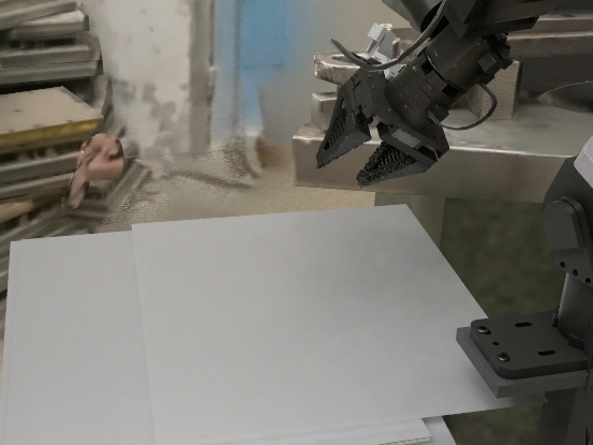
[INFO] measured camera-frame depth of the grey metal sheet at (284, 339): 31.6 inches.
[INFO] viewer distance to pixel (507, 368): 26.9 inches.
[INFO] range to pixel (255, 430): 27.3 inches.
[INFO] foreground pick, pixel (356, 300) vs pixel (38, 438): Pixel (38, 438).
